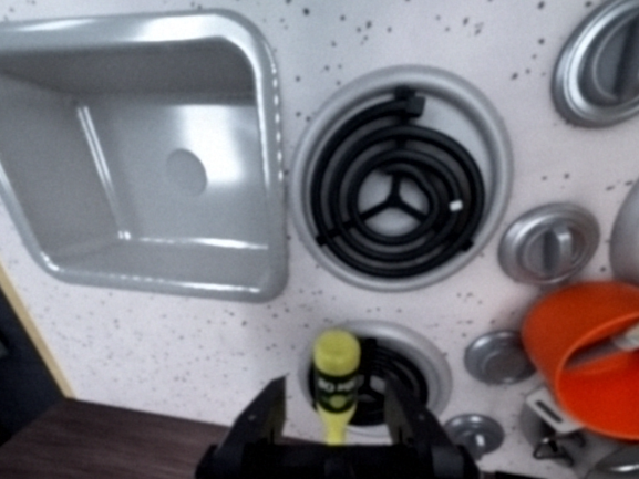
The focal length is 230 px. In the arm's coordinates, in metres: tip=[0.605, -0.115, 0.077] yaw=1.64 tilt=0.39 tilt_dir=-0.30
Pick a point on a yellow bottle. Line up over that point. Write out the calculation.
Yellow bottle: at (335, 366)
Going straight down, the gripper lands at: (340, 364)
Gap right in the image ~ -0.003 m
Gap up in the image ~ -0.002 m
Image right, in the arm's axes = (cos(yaw), sin(yaw)) = (cos(1.64), sin(1.64)) = (-0.069, 0.998)
Image up, in the arm's axes = (-sin(yaw), cos(yaw)) = (-0.998, -0.069)
Move = gap right * image right + gap up * image up = -0.003 * (-0.069, 0.998) + (-0.002) * (-0.998, -0.069) = (0.002, -0.003) m
Target = tip + move = (0.605, -0.115) + (0.002, -0.003) = (0.607, -0.118) m
Distance to move = sqrt(0.002**2 + (-0.003)**2) = 0.004 m
Lined up already (within 0.02 m)? 0.004 < 0.02, so yes
